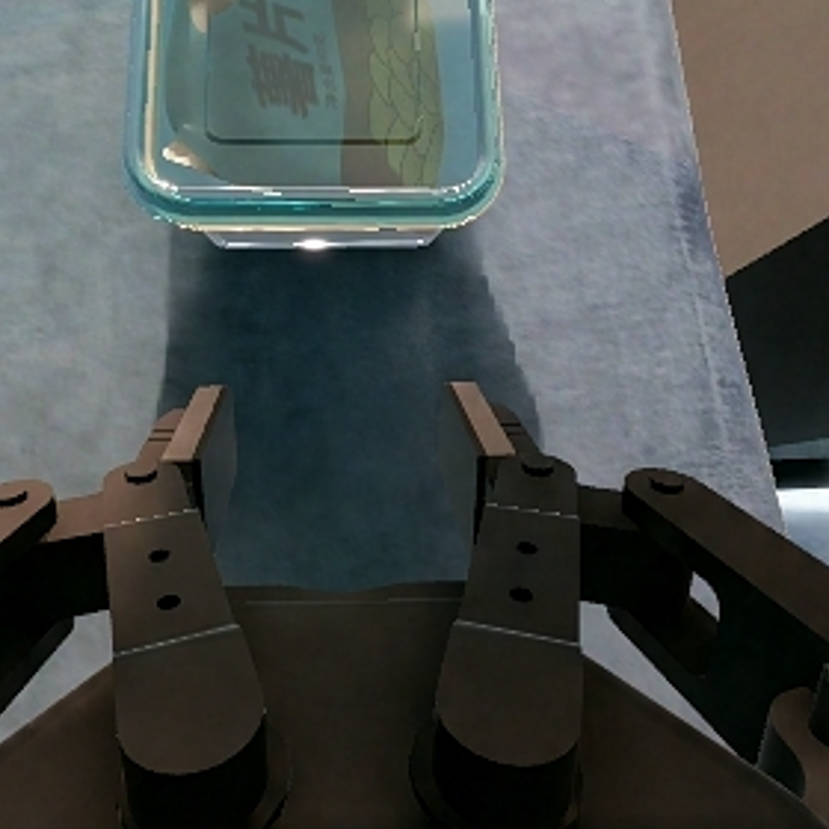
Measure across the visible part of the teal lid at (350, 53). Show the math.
Real size ≈ 10.6 cm
Edge pixels: (128, 53), (494, 53)
Size in the image = 494 - 128 = 366 px
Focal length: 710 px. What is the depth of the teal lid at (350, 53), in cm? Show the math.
Depth = focal length × real size / size in the image = 710 × 10.6 / 366 = 20.6 cm
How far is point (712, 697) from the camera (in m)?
0.095
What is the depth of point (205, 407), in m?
0.142
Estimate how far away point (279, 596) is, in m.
0.088
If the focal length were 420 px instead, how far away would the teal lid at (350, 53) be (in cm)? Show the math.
Depth = focal length × real size / size in the image = 420 × 10.6 / 366 = 12.2 cm
